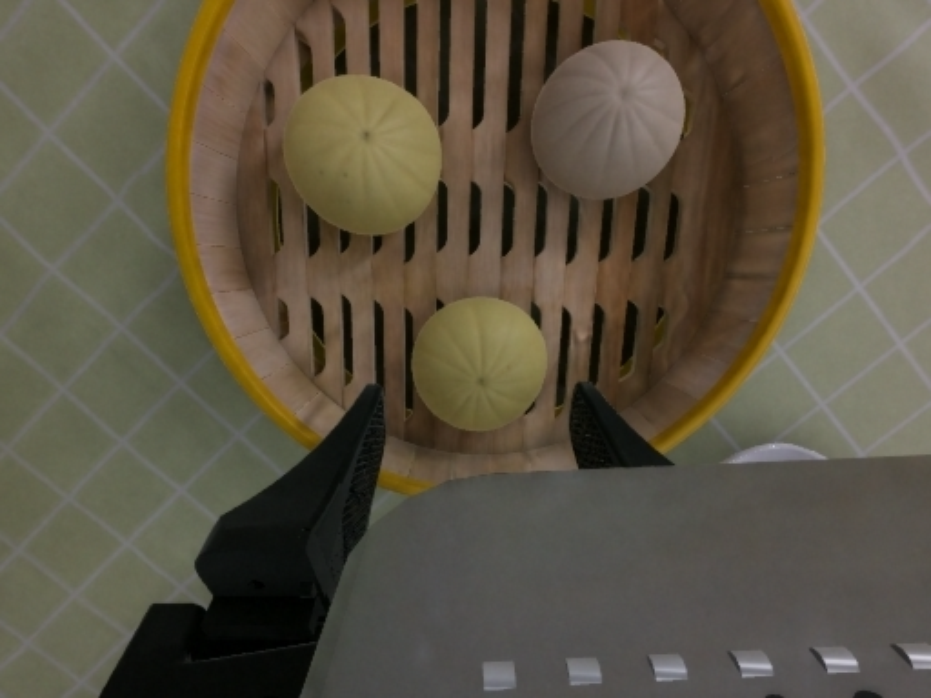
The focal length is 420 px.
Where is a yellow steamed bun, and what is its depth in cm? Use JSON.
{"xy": [480, 362], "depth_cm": 15.2}
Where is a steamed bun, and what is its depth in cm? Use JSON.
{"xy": [610, 119], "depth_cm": 13.5}
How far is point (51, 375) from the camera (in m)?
0.216
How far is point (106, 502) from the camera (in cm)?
22.9
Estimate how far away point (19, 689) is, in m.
0.254
